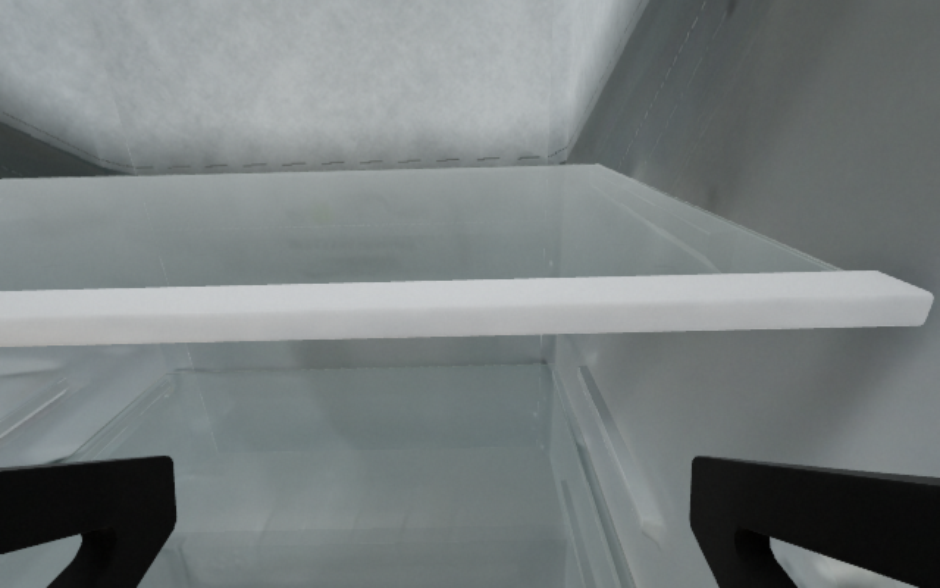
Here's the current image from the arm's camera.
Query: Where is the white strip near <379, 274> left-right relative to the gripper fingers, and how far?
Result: 17 mm left.
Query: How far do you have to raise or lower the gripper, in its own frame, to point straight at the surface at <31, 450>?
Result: 112 mm down.
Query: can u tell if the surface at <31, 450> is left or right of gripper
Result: Left.
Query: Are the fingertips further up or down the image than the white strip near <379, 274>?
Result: Down.
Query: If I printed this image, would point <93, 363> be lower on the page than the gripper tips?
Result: No.
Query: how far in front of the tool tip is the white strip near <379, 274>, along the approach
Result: 37 mm.
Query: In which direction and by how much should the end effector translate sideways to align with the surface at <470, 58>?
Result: 8 mm right.
